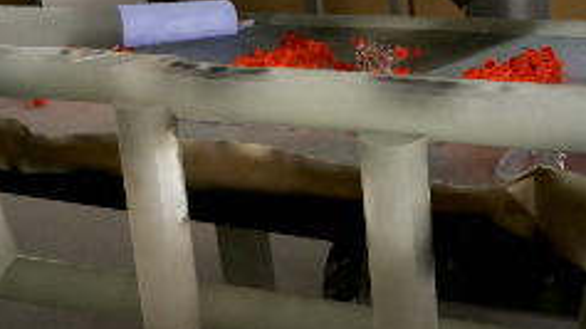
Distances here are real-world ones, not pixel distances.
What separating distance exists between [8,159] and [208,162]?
23.0 cm

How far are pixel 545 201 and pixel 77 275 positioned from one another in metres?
0.402

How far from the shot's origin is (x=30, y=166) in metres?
0.899

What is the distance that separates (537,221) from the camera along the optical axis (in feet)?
2.191

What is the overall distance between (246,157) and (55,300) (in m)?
0.210

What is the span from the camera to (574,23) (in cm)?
117.8

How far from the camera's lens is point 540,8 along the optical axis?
5.121ft

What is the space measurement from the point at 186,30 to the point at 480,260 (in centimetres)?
68.2

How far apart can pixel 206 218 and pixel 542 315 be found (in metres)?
0.959

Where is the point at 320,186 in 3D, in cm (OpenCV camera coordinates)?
(2.3, 1.8, 75.2)

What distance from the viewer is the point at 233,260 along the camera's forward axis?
924 millimetres

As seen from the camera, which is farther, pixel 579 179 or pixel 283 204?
pixel 283 204

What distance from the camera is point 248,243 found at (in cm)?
90.8

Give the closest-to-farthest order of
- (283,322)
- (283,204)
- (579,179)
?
(579,179)
(283,322)
(283,204)

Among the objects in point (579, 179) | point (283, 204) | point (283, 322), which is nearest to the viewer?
point (579, 179)

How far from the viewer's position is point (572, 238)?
2.125 feet

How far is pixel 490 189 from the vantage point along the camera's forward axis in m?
0.664

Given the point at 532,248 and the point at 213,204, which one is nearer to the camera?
the point at 532,248

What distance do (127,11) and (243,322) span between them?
649 millimetres

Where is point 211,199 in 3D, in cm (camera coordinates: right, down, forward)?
(-7.0, 3.0, 80.8)

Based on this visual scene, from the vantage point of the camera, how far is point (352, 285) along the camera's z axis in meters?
1.785

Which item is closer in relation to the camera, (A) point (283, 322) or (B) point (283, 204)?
(A) point (283, 322)

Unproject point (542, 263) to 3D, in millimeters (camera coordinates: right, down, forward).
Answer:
(185, 73, 667)
